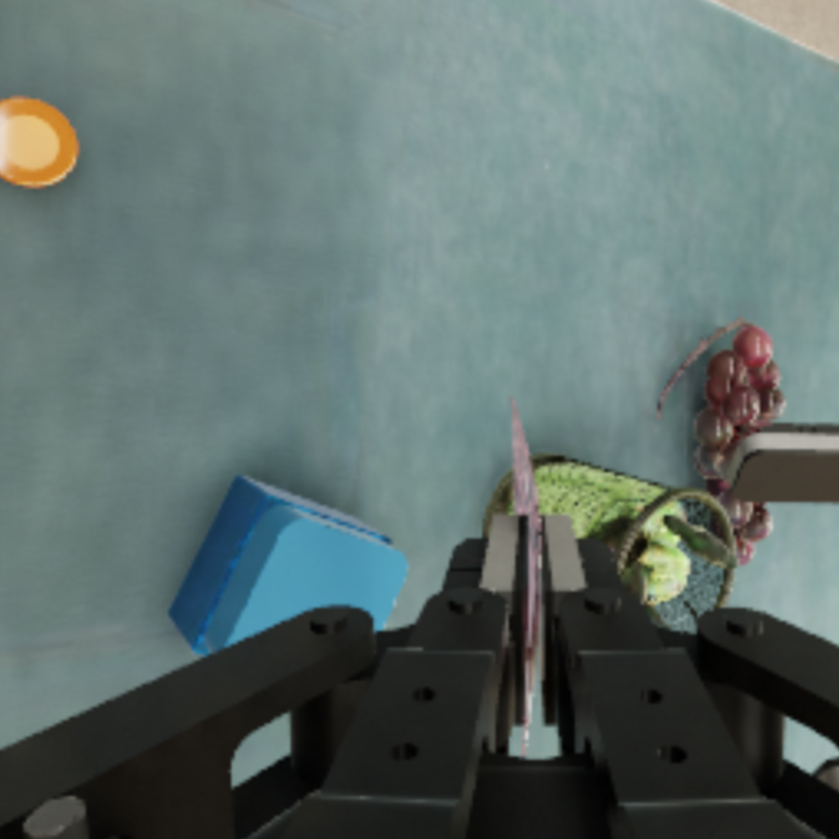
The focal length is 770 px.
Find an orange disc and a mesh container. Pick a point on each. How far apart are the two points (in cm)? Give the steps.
Orange disc: pixel (24, 133), depth: about 26.5 cm
Mesh container: pixel (619, 546), depth: about 33.6 cm
Offset in the image plane: about 26.7 cm
Depth offset = 33.6 - 26.5 = 7.1 cm
Total distance = sqrt(offset in the image plane^2 + depth offset^2) = sqrt(26.7^2 + 7.1^2) = 27.6 cm
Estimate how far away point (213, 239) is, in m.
0.314
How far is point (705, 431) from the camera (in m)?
0.486
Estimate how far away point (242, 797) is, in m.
0.099
